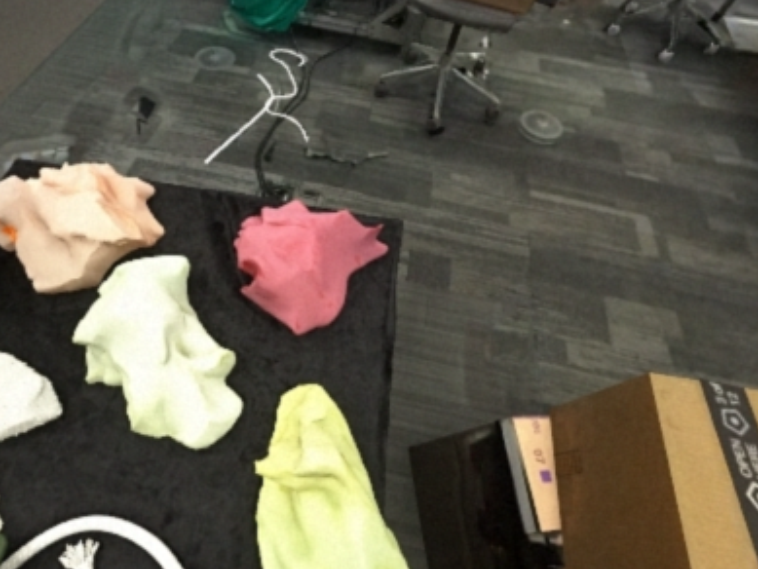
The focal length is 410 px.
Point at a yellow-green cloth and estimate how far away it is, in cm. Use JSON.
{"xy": [310, 525], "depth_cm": 37.9}
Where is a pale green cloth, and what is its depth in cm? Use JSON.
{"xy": [119, 332], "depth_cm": 43.0}
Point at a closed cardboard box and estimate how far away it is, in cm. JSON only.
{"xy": [725, 542], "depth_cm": 50.0}
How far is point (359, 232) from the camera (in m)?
0.539
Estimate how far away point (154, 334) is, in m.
0.432
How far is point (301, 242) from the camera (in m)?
0.507
